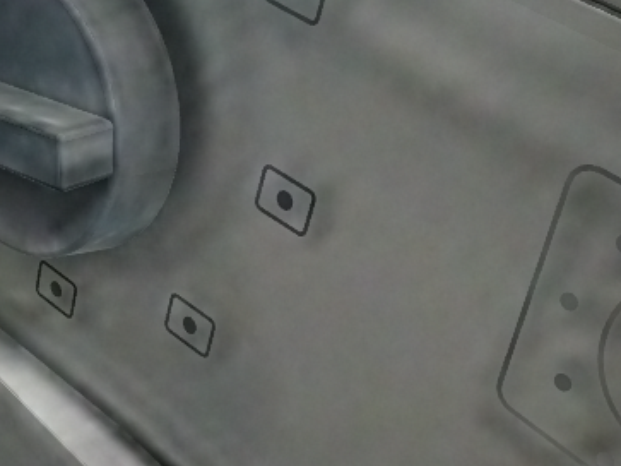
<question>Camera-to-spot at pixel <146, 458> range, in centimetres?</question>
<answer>17.7 cm</answer>
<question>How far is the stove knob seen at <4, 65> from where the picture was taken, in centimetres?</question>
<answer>15.8 cm</answer>
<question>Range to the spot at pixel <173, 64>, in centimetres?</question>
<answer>15.4 cm</answer>
